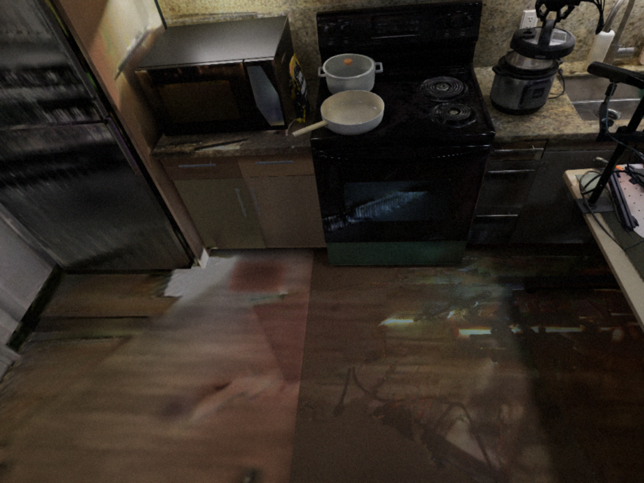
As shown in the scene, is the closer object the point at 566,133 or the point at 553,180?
the point at 566,133

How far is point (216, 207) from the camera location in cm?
220.0

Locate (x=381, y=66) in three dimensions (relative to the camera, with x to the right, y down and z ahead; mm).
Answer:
(276, -812, 1862)

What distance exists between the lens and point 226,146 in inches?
73.54

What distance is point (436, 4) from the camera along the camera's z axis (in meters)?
1.823

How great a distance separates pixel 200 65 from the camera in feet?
5.473

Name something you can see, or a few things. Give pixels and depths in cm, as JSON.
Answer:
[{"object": "cabinet door", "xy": [233, 206], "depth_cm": 218.3}, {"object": "oven door", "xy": [387, 197], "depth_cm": 192.1}, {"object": "microwave door", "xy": [210, 87], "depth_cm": 173.5}, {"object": "pale pan", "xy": [366, 112], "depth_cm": 180.1}]

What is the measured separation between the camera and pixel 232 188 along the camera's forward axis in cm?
208.4

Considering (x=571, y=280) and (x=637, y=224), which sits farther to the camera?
(x=571, y=280)

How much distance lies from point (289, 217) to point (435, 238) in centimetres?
79.2

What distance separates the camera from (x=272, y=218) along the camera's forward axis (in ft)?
7.331

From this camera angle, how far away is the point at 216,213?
223.4 cm

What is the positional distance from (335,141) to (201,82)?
0.629 m

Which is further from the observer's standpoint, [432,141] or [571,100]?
[571,100]

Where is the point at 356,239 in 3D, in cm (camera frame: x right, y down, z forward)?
(18.8, -0.8, 216.8)

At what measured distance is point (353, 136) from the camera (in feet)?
5.587

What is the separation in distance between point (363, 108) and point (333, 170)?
1.026ft

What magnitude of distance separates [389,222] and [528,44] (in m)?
0.953
